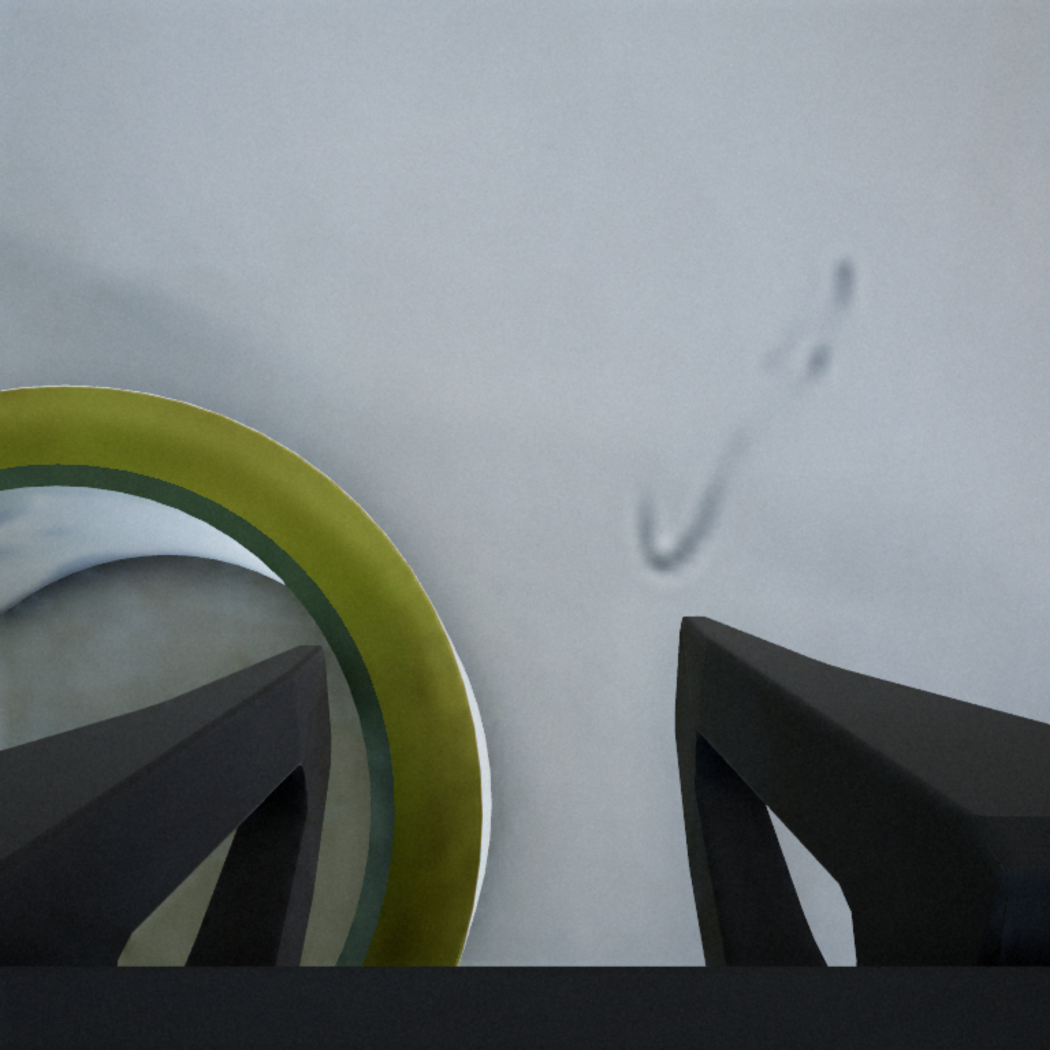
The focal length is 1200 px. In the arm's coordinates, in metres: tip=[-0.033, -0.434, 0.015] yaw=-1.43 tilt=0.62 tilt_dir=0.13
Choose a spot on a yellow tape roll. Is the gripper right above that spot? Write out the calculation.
Yellow tape roll: at (66, 514)
Spot straight below the gripper: (506, 709)
Offset right in the picture ≈ -0.058 m
Offset up in the picture ≈ 0.023 m
Picture right, in the arm's axes = (cos(yaw), sin(yaw)) = (cos(-1.43), sin(-1.43)) = (0.140, -0.990)
Picture up, in the arm's axes = (-sin(yaw), cos(yaw)) = (0.990, 0.140)
Move = offset right · picture right + offset up · picture up = -0.058 · (0.140, -0.990) + 0.023 · (0.990, 0.140) = (0.015, 0.061) m
Target = tip + move = (-0.033, -0.434) + (0.015, 0.061) = (-0.018, -0.373) m
Length of the move = √(0.015² + 0.061²) = 0.063 m
Lined up (within 0.02 m)? 0.063 ≥ 0.02, so no
